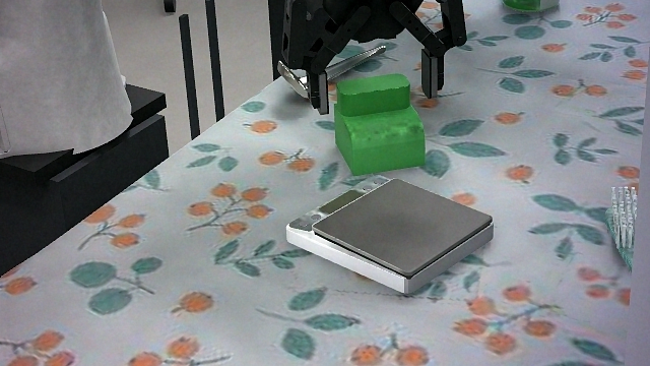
* **estimated 3D distance, the kitchen scale at pixel (346, 229) to the green toy block at pixel (379, 121):** 0.14 m.
* **the silver spoon at pixel (334, 71) z-depth:** 1.22 m.
* **the green toy block at pixel (379, 121) depth value:** 1.05 m.
* **measured depth of the kitchen scale at pixel (346, 229):** 0.94 m.
* **foreground pick, point (318, 104) vs point (521, 10):** Point (318, 104).
* **point (134, 124) distance to camera:** 1.15 m.
* **point (23, 9) depth estimate:** 1.04 m.
* **depth at point (50, 67):** 1.07 m.
